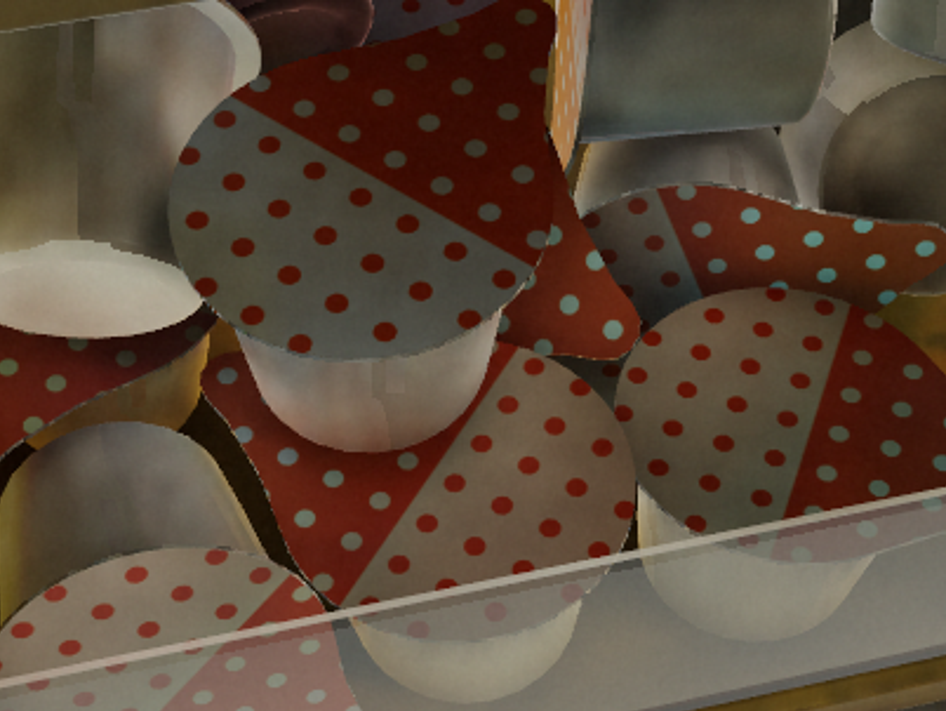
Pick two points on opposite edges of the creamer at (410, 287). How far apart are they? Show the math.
Real span ≈ 3.7 cm
Opposite edges: (341, 51), (451, 422)
Span in the image = √((451 − 341)² + (422 − 51)²) = 387 px
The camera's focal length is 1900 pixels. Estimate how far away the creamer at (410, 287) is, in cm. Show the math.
Depth = focal length × real span ÷ span in the image = 1900 × 3.7 ÷ 387 = 18.2 cm
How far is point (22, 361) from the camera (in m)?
0.194
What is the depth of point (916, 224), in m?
0.198
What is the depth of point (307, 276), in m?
0.169
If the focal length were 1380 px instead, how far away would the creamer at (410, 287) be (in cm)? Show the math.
Depth = focal length × real span ÷ span in the image = 1380 × 3.7 ÷ 387 = 13.2 cm
